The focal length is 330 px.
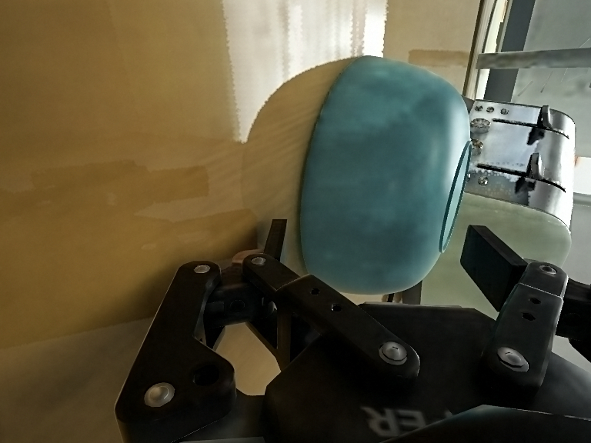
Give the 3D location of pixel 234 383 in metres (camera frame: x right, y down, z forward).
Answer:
(-0.013, 0.036, 0.074)

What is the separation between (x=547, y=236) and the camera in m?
0.364

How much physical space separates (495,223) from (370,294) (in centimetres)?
24.4

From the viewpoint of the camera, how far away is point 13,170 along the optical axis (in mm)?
74

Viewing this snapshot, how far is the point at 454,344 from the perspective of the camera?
0.084 metres

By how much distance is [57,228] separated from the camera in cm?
8.4

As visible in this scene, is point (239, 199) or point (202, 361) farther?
point (239, 199)

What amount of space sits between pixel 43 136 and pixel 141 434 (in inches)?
2.69

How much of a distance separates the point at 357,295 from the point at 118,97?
0.948ft

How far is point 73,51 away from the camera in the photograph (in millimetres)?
78

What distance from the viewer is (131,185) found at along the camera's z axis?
0.323ft

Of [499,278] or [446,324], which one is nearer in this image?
[446,324]

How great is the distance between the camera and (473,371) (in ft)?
0.251

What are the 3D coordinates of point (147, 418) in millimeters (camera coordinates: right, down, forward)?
(-28, 38, 64)

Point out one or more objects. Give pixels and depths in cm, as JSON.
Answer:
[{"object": "teal bowl", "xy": [394, 128], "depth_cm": 17.0}]

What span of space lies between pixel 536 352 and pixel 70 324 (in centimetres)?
11.8

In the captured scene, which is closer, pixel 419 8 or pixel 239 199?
pixel 239 199

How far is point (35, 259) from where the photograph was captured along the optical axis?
81 millimetres
